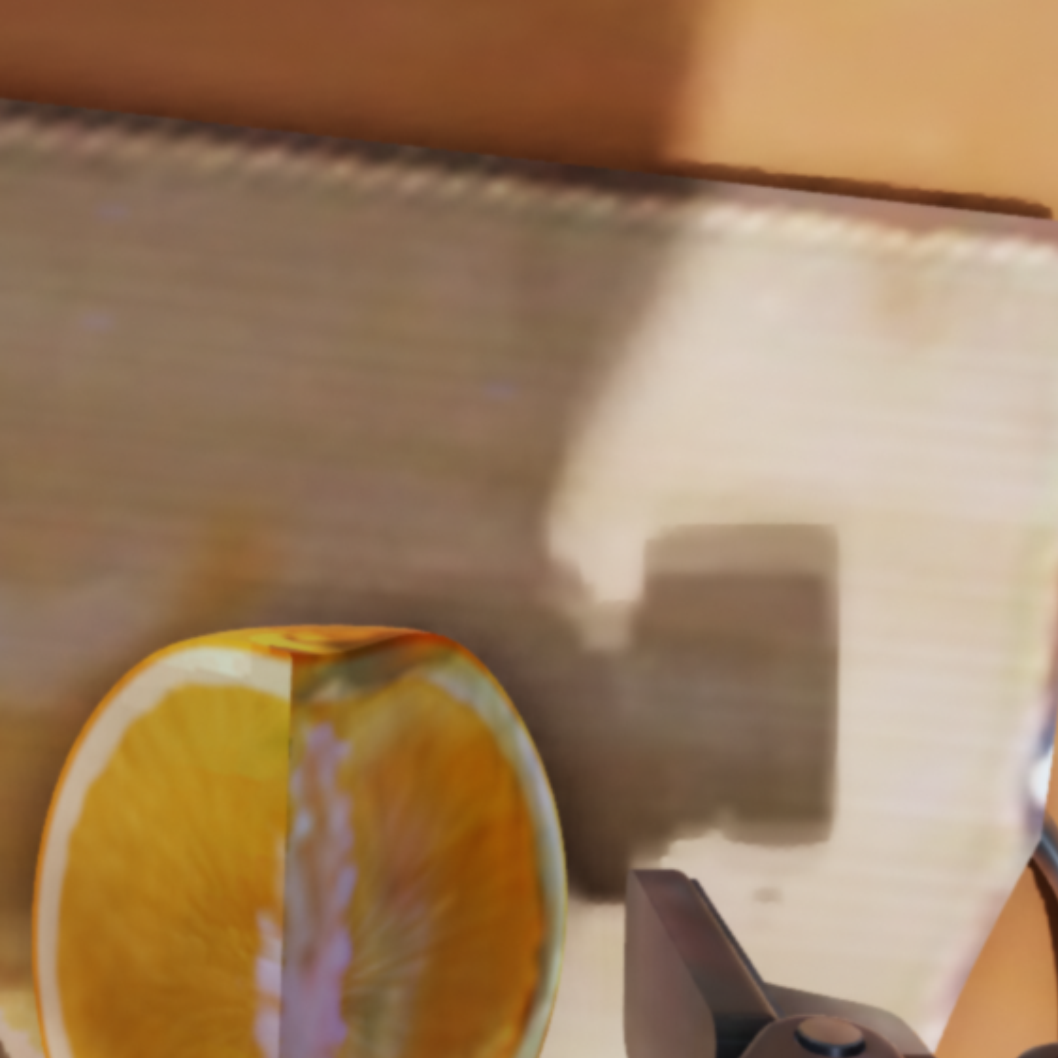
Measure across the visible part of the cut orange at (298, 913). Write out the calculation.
Physical size ≈ 6.3 cm
Endpoints: (32, 913), (567, 913)
Size in the image = 567 - 32 = 535 px
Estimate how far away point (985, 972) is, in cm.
20.9
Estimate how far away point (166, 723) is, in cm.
16.0
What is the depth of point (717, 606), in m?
0.19
